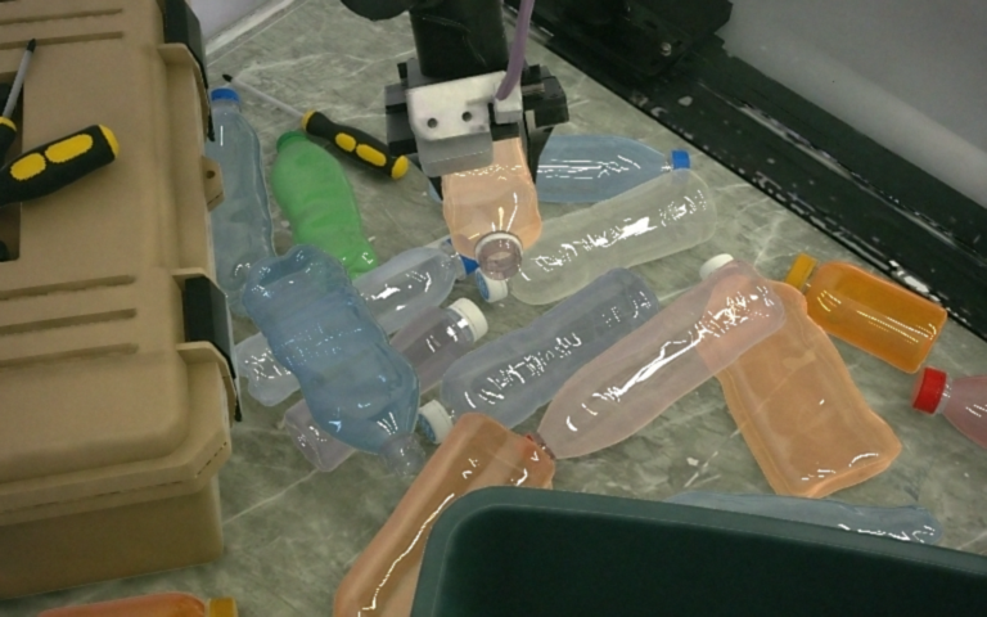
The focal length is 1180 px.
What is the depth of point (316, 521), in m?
0.866
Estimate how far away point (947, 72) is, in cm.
114.5
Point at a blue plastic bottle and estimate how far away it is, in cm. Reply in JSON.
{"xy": [325, 320], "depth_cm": 86.5}
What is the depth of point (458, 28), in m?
0.691
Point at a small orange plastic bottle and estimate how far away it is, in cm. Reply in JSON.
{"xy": [906, 315], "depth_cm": 91.5}
